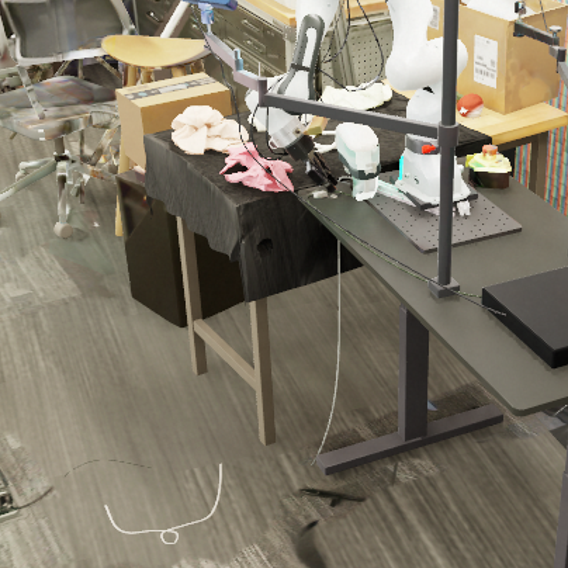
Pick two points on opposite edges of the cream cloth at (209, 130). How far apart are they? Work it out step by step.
Real size ≈ 21.1 cm
Opposite edges: (176, 130), (246, 130)
Size in the image = 246 - 176 = 70 px
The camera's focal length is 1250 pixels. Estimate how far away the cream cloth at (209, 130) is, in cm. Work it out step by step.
Distance from the camera = focal length * real size / size in the image = 1250 * 21.1 / 70 = 376.8 cm
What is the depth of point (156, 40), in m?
4.961
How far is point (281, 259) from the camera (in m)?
3.637
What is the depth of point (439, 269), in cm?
300.1
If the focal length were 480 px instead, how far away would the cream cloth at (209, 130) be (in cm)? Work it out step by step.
Distance from the camera = focal length * real size / size in the image = 480 * 21.1 / 70 = 144.7 cm
